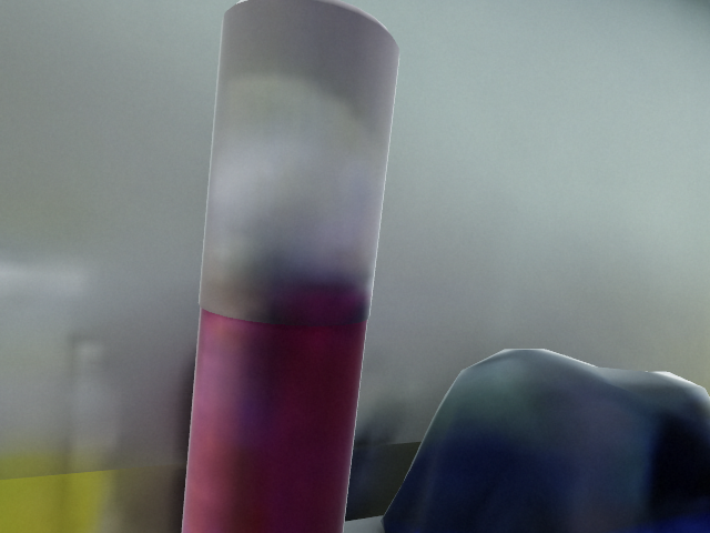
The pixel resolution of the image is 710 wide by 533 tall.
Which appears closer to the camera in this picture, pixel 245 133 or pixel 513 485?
pixel 245 133

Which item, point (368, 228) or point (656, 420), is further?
point (656, 420)

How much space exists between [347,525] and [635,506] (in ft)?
0.538

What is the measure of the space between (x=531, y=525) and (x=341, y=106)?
0.176 metres

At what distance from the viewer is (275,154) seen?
4.05 inches

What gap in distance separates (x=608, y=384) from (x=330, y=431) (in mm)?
156

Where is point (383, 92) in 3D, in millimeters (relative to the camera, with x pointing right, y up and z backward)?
(8, 47, -114)

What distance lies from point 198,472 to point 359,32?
4.80 inches

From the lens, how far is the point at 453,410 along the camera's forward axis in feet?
0.759

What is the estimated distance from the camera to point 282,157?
10.3 centimetres

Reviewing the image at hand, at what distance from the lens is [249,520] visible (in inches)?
4.33

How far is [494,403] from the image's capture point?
0.207m

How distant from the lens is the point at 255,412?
0.108 m

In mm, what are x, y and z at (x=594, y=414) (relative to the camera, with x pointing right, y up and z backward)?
(106, -66, -189)

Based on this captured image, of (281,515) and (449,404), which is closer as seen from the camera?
(281,515)

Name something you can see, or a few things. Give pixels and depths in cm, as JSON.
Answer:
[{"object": "upright tube", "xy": [240, 450], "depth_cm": 10.9}]

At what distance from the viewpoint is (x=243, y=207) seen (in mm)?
105

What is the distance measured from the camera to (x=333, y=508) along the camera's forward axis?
122mm
